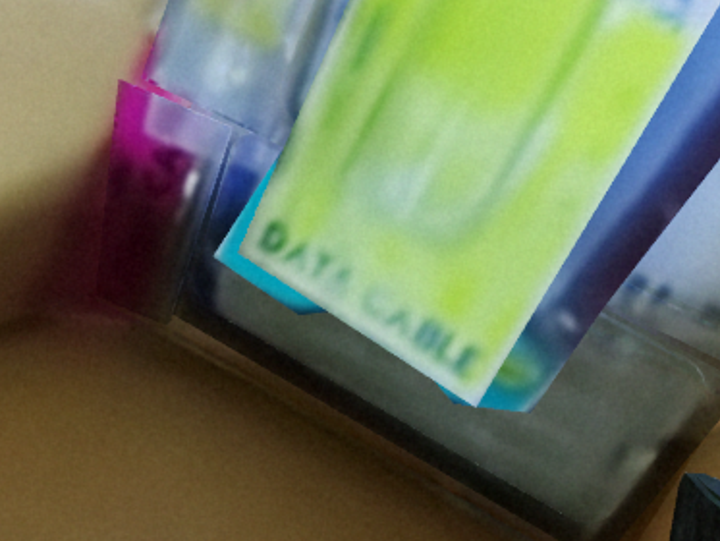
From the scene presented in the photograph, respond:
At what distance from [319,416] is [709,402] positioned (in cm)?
13.8

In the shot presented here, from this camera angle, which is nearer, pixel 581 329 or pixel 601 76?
pixel 601 76

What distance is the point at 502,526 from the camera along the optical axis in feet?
1.03

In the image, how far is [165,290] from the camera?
1.010 ft

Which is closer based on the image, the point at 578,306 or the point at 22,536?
the point at 22,536

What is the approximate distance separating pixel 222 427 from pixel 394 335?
80 mm

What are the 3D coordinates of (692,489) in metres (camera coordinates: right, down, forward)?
(0.038, 0.025, 0.099)

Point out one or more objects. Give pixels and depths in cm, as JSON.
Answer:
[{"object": "green data cable pack", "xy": [441, 111], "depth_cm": 21.4}]

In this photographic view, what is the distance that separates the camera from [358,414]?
0.31m

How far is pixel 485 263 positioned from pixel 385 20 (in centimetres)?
6.7

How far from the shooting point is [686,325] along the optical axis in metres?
0.23

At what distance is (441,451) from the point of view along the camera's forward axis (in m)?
0.31

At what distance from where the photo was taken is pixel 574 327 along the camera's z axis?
0.727ft

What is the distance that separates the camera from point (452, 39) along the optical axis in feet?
0.69

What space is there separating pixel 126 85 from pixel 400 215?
0.10 m

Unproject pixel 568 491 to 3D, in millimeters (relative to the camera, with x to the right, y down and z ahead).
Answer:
(70, 74, 287)

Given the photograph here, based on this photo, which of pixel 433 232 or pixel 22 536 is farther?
pixel 433 232

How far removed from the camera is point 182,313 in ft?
1.06
